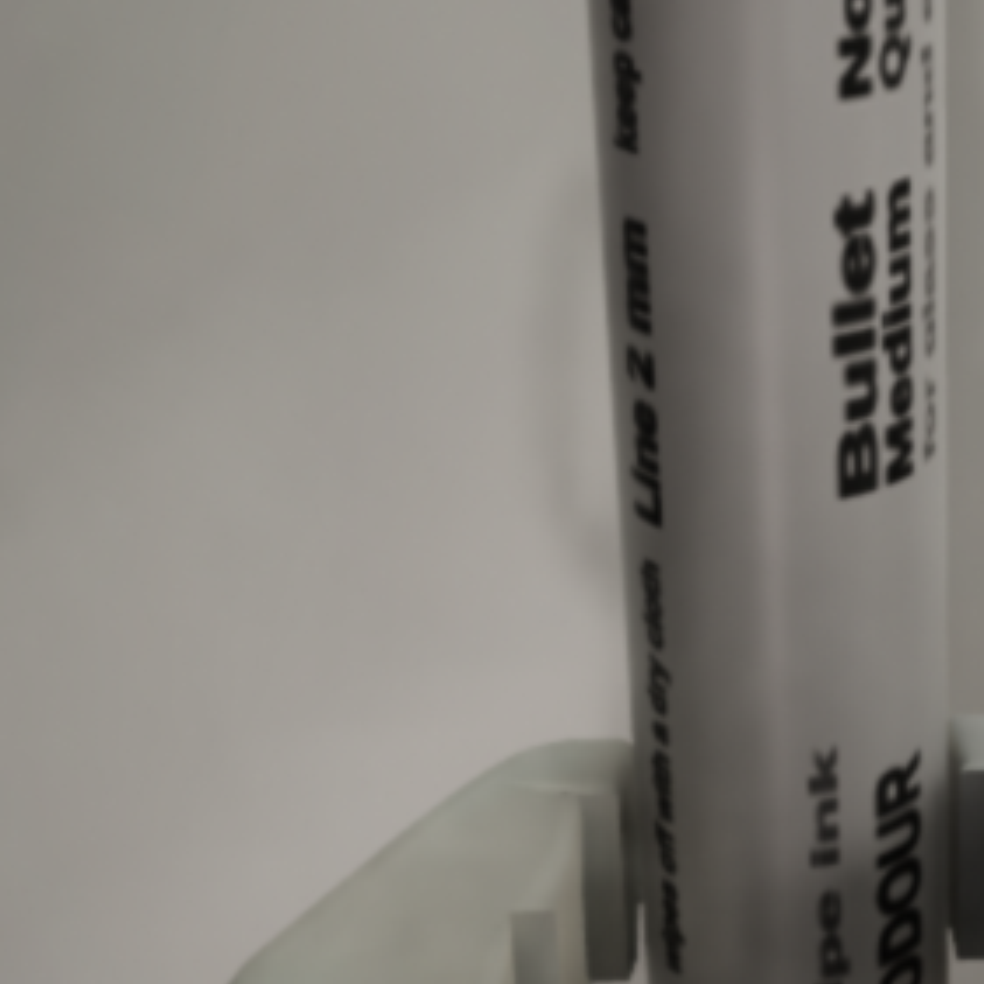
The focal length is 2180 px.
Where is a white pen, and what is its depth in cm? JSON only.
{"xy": [828, 162], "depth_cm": 8.7}
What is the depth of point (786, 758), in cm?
9.6
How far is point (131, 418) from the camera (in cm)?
19.5
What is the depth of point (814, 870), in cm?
9.8
